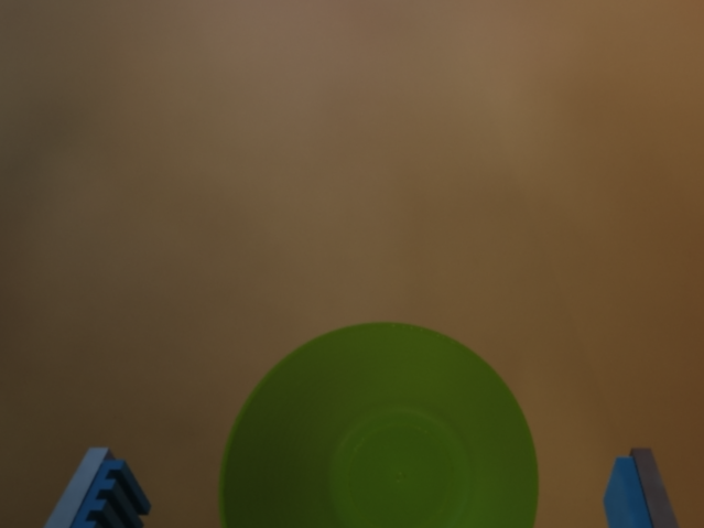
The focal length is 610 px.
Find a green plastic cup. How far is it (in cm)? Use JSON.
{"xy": [328, 470], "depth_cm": 22.0}
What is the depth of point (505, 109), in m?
0.269
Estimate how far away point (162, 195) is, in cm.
25.5
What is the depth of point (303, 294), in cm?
24.3
